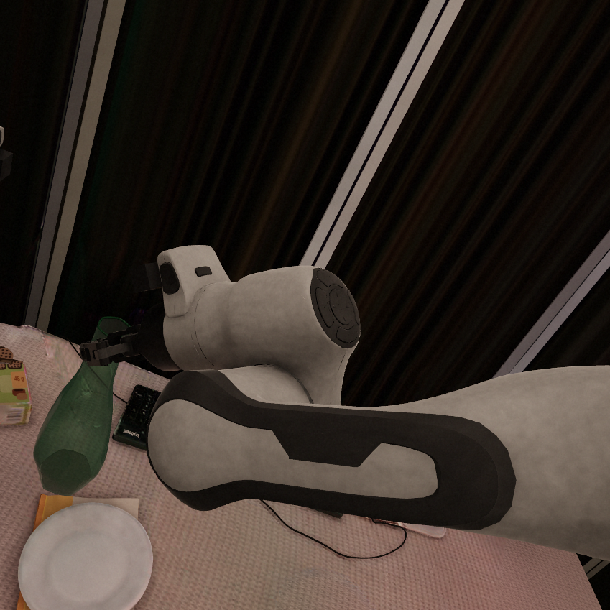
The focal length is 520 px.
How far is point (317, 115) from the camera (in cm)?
109.0
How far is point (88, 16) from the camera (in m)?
1.005
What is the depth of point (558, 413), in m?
0.284
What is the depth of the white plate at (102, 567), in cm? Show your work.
Physical span ≈ 17.5 cm
Edges: (18, 565), (152, 565)
Span in pixels = 152 - 18 = 134 px
Depth = focal length · physical span / span in pixels = 520 · 17.5 / 134 = 67.9 cm
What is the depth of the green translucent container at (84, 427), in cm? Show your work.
Physical span ≈ 8.4 cm
Edges: (46, 418), (109, 434)
Span in pixels = √((109 - 46)² + (434 - 418)²) = 65 px
Depth = focal length · physical span / span in pixels = 520 · 8.4 / 65 = 67.2 cm
